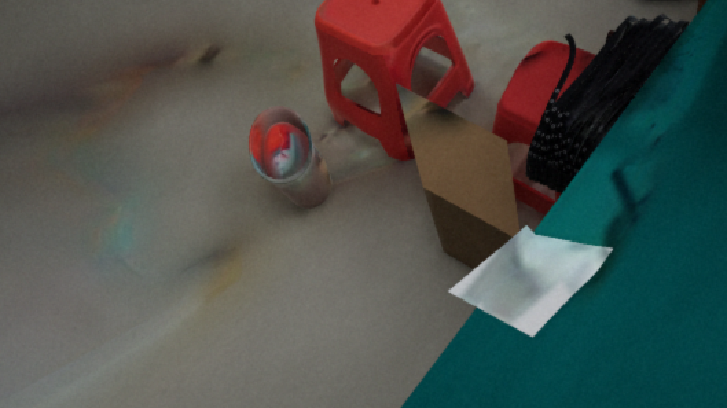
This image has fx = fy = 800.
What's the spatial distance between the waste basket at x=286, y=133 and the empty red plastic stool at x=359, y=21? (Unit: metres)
0.45
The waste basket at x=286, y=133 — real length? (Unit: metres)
0.37
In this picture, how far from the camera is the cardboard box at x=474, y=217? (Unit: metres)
2.19
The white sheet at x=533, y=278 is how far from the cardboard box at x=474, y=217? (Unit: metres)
0.47
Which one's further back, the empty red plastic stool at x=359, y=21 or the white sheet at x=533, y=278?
empty red plastic stool
